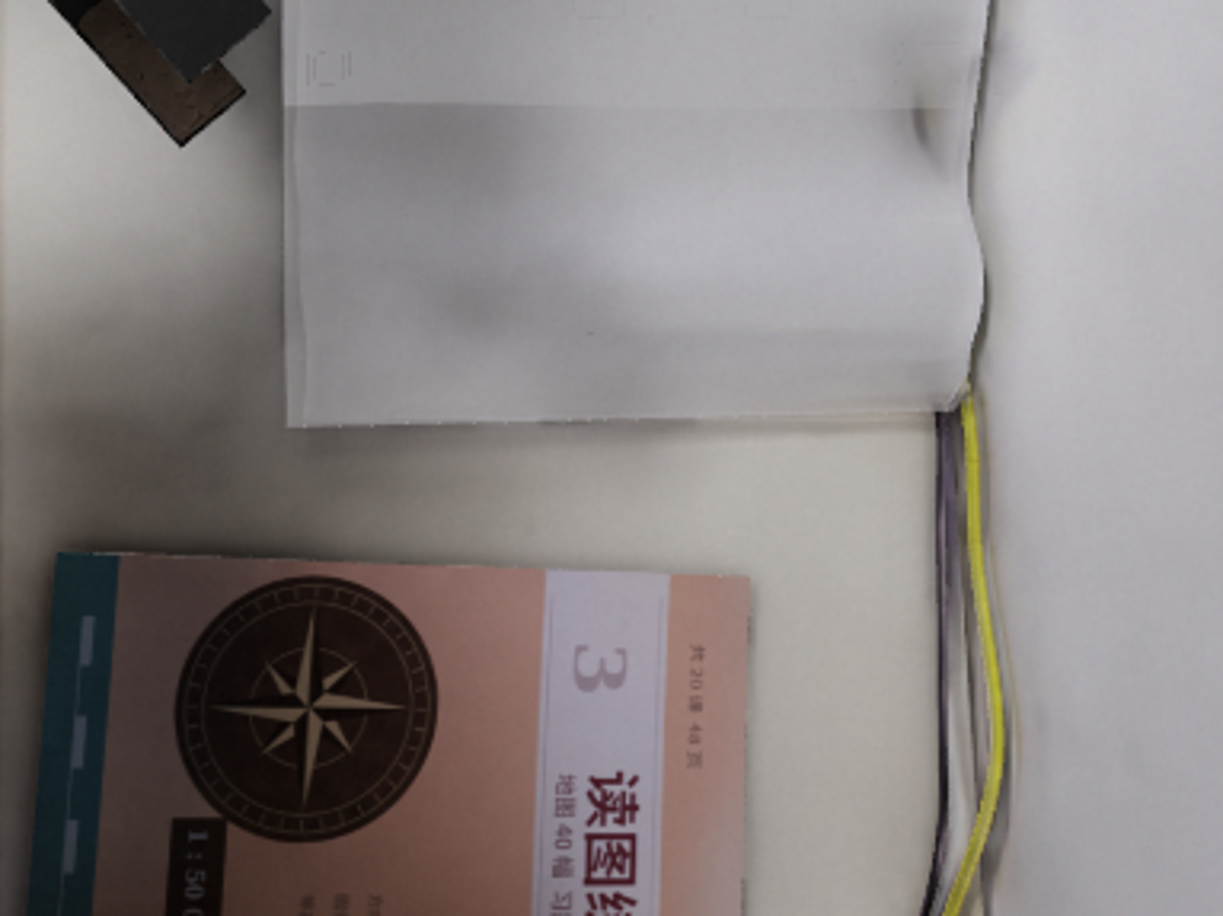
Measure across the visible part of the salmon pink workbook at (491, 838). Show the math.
Real span ~ 29.6 cm
Endpoints: (35, 829), (743, 843)
Span in pixels = sqrt((743 - 35)**2 + (843 - 829)**2) = 708 px
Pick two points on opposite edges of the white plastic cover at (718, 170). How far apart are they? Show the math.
Real span ~ 30.4 cm
Endpoints: (284, 170), (954, 170)
Span in pixels = 954 - 284 = 670 px
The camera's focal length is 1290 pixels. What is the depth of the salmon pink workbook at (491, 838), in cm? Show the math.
Depth = focal length * real span / span in pixels = 1290 * 29.6 / 708 = 53.9 cm
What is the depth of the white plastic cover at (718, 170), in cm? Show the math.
Depth = focal length * real span / span in pixels = 1290 * 30.4 / 670 = 58.5 cm
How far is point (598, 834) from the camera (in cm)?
55.1
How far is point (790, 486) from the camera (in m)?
0.59
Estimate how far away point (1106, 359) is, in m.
0.52
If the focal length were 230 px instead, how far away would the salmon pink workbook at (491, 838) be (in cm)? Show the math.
Depth = focal length * real span / span in pixels = 230 * 29.6 / 708 = 9.6 cm
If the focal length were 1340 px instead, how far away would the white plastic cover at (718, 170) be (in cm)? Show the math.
Depth = focal length * real span / span in pixels = 1340 * 30.4 / 670 = 60.8 cm
